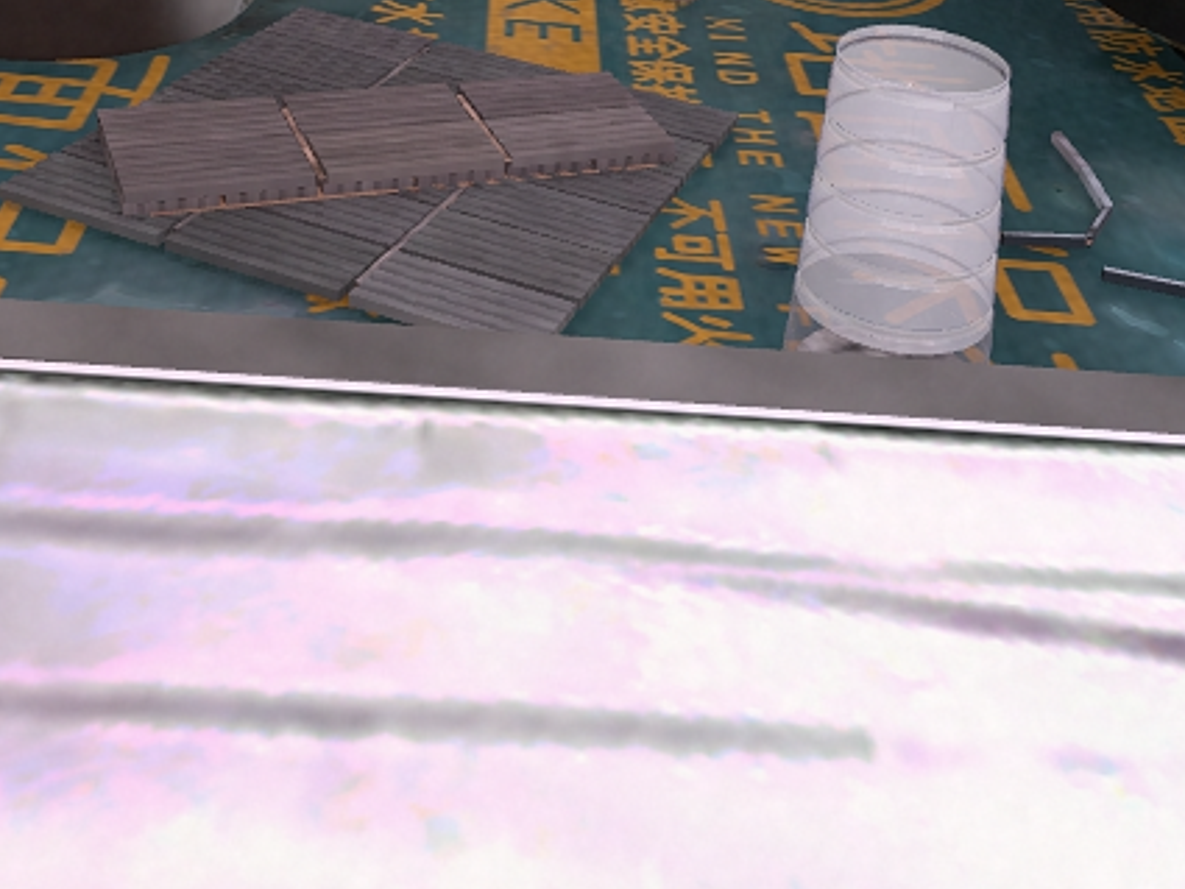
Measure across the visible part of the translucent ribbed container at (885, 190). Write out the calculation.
Real size ≈ 7.6 cm
Opposite edges: (811, 185), (1000, 199)
Size in pixels = √((1000 − 811)² + (199 − 185)²) = 190 px
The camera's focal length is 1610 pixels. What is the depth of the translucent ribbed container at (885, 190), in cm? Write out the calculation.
Distance = focal length × real size ÷ size in pixels = 1610 × 7.6 ÷ 190 = 64.4 cm
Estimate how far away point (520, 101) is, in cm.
89.7
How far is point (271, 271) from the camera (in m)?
0.746
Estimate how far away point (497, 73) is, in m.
0.963
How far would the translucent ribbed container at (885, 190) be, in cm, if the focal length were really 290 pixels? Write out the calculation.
Distance = focal length × real size ÷ size in pixels = 290 × 7.6 ÷ 190 = 11.6 cm
